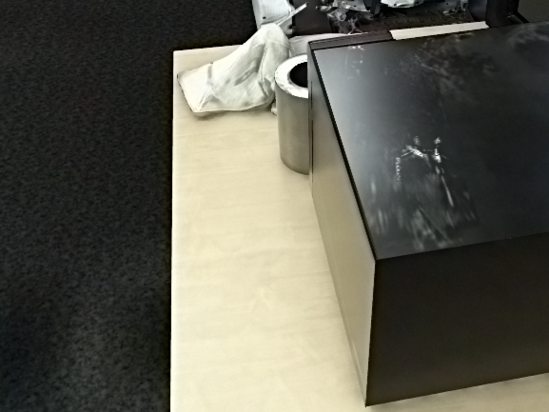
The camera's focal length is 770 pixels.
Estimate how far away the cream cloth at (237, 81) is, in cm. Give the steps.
Real size ≈ 20.7 cm
Edges: (189, 108), (294, 50)
Size in the image = sqrt((294 - 189)^2 + (108 - 50)^2) = 120 px
Distance = focal length * real size / size in the image = 770 * 20.7 / 120 = 132.8 cm
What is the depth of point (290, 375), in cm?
89.2
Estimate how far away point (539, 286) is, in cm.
74.4
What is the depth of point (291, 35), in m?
1.61
